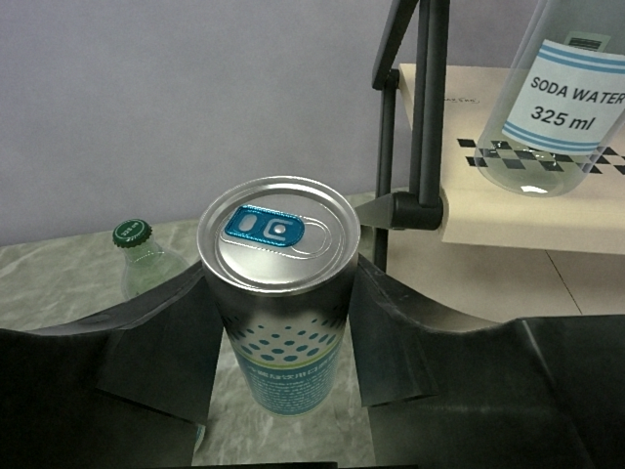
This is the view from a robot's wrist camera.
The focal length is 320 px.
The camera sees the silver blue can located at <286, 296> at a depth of 8.9 centimetres.
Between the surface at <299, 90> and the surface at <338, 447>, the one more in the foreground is the surface at <338, 447>.
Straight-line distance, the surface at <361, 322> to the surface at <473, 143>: 18.8 centimetres.
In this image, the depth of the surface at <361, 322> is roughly 10.5 centimetres.
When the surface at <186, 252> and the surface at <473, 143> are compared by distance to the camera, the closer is the surface at <473, 143>.
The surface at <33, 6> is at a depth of 29.2 centimetres.
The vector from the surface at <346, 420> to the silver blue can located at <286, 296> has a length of 27.9 centimetres.
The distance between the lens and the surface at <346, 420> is 31.1 centimetres.
